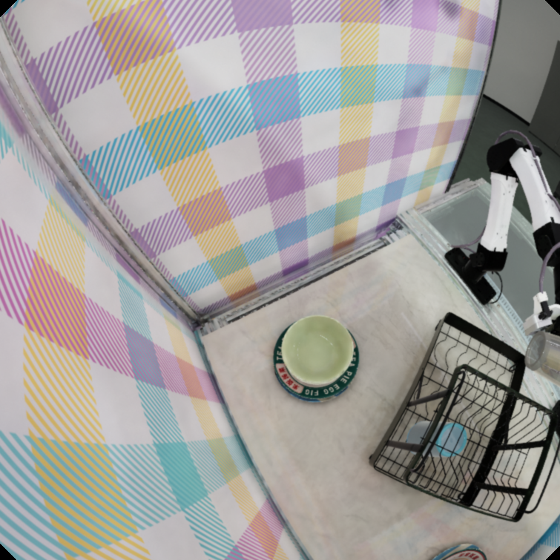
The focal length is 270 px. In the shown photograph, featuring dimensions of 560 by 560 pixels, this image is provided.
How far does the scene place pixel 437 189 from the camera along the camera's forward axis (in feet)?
2.694

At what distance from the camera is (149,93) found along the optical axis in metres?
0.270

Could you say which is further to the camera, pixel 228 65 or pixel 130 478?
pixel 228 65

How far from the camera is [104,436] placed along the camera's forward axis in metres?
0.176

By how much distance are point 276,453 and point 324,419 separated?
13.6 cm

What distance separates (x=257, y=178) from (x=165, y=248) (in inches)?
9.24

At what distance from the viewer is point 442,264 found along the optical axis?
71.3 centimetres

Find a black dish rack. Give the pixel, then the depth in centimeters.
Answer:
(502, 347), 50.3 centimeters

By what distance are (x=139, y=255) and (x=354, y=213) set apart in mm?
566

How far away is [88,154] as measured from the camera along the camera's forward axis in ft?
0.946

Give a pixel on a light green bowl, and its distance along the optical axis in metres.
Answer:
(314,346), 0.612 metres

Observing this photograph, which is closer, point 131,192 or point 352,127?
point 131,192

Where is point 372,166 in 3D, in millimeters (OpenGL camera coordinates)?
(232, 285, -597)

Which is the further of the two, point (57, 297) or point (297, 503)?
point (297, 503)

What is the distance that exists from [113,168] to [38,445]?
37.6cm

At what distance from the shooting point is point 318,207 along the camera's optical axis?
634mm

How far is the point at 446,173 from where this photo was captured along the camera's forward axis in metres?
0.765

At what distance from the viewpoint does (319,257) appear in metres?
0.814

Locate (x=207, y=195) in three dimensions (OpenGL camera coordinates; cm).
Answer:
(-13.5, 15.7, -46.3)
